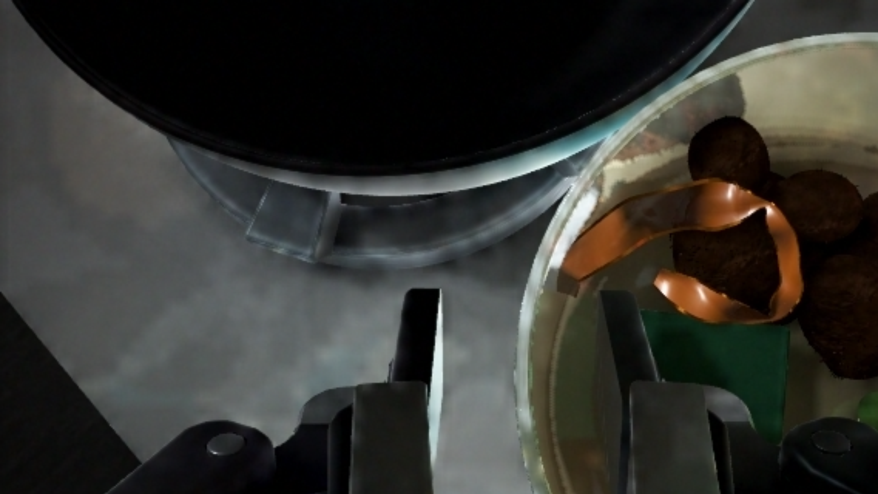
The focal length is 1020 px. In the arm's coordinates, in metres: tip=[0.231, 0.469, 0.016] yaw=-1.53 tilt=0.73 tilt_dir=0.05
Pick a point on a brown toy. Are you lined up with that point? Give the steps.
Brown toy: pixel (798, 240)
Where the gripper would land, going straight down: (513, 392)
Offset right in the picture ≈ 0.056 m
Offset up in the picture ≈ 0.022 m
Picture right, in the arm's axes = (cos(yaw), sin(yaw)) = (cos(-1.53), sin(-1.53)) = (0.041, -0.999)
Picture up, in the arm's axes = (-sin(yaw), cos(yaw)) = (0.999, 0.041)
Move = offset right × picture right + offset up × picture up = 0.056 × (0.041, -0.999) + 0.022 × (0.999, 0.041) = (0.024, -0.055) m
Target = tip + move = (0.231, 0.469) + (0.024, -0.055) = (0.255, 0.414) m
Distance to move = √(0.024² + (-0.055)²) = 0.060 m
Lined up (within 0.02 m)? 0.060 ≥ 0.02, so no
